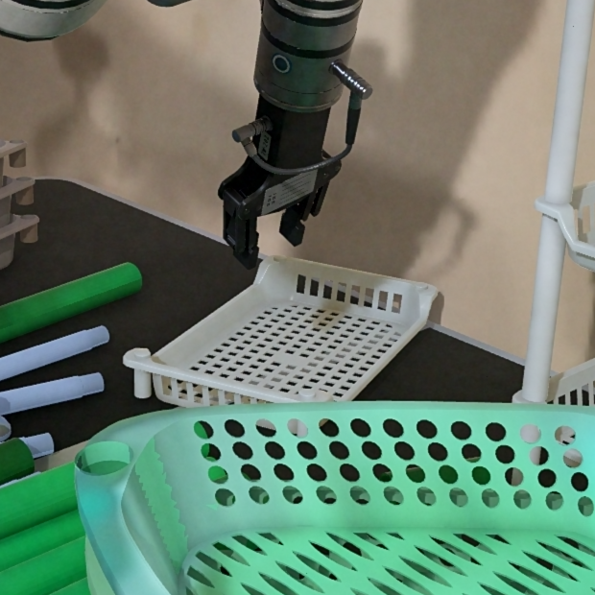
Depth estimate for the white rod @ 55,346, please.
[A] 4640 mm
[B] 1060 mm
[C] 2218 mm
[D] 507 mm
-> B
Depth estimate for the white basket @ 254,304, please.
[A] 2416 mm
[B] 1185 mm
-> B
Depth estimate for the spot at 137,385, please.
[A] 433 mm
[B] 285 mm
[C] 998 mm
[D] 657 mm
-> C
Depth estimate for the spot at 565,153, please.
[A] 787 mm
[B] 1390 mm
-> A
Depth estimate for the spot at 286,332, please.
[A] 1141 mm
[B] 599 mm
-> A
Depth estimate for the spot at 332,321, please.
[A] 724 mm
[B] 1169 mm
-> B
